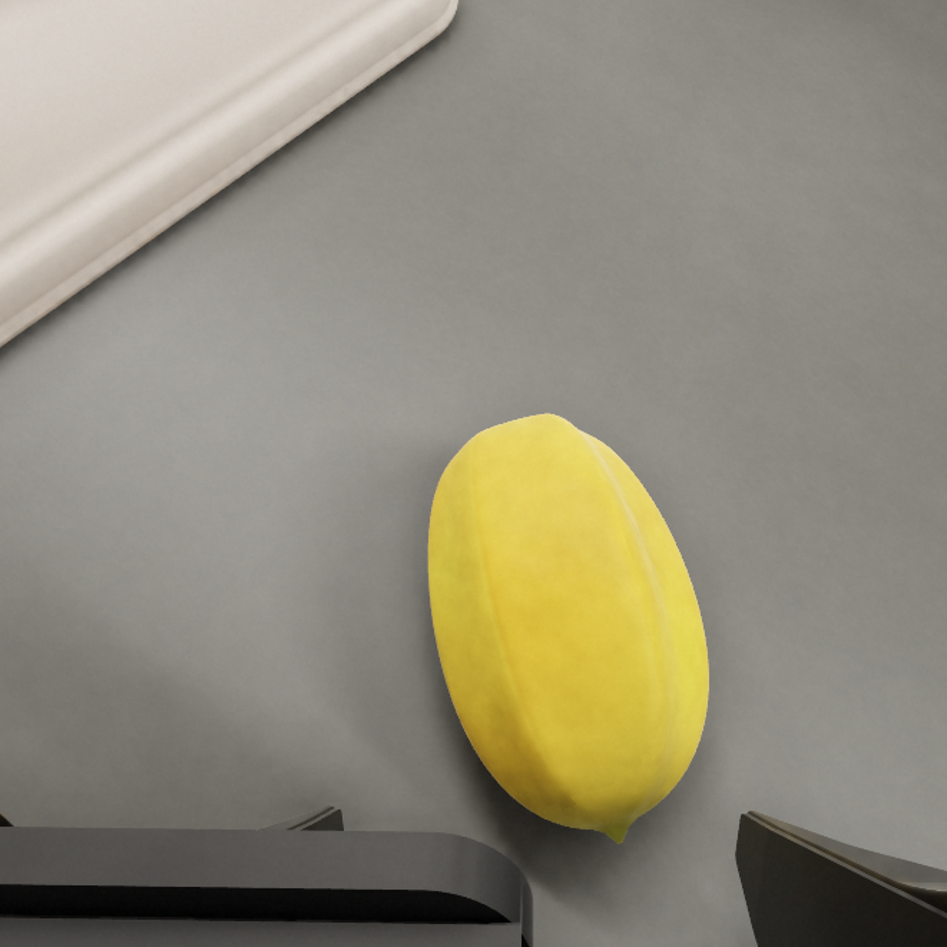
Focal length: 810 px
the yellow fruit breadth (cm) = 5.2
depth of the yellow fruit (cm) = 15.3
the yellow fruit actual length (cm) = 7.9
